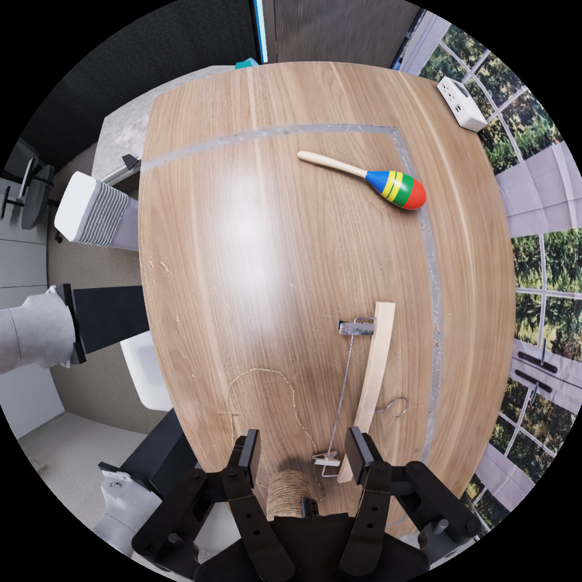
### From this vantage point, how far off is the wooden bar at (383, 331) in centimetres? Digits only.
27.2

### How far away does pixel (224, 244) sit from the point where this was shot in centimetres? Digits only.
28.4

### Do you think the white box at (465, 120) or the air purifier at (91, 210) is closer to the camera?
white box

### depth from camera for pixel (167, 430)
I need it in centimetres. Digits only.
55.5

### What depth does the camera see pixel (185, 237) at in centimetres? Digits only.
28.3

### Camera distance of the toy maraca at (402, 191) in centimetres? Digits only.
23.8

